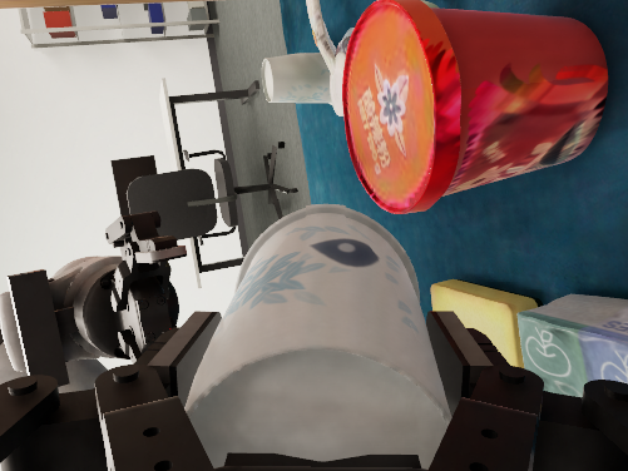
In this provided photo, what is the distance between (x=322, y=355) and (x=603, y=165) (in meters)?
0.276

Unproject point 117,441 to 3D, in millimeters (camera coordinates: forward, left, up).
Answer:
(77, 29, -30)

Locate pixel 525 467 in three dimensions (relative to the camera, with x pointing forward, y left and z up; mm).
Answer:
(71, -29, -32)

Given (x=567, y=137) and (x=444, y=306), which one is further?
(x=444, y=306)

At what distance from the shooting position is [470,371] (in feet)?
0.373

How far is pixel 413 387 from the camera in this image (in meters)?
0.096

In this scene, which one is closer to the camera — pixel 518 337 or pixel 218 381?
pixel 218 381

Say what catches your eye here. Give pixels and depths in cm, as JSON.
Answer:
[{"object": "red tub", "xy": [529, 82], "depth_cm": 26.7}]

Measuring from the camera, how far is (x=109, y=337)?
39.8cm

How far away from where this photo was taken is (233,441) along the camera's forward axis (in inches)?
3.90

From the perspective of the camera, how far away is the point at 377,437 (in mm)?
98

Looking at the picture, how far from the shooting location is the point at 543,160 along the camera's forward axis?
304 millimetres

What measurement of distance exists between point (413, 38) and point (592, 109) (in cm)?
11.7

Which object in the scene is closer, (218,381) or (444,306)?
(218,381)

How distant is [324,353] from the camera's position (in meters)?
0.095

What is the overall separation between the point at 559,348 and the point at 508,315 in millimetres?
69

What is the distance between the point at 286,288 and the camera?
0.115 meters

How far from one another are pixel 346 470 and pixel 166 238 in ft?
0.854
